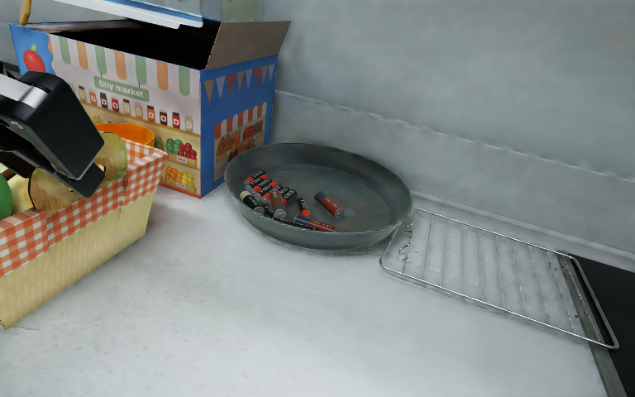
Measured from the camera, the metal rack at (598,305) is 39.1 centimetres away.
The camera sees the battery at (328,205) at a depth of 48.0 centimetres.
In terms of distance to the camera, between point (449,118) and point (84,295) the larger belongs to point (449,118).
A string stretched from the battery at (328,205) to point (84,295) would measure 27.7 centimetres.
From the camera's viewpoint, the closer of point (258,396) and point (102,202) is point (258,396).
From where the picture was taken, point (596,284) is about 43.0 centimetres away.
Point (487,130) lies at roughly 52.7 centimetres from the camera.
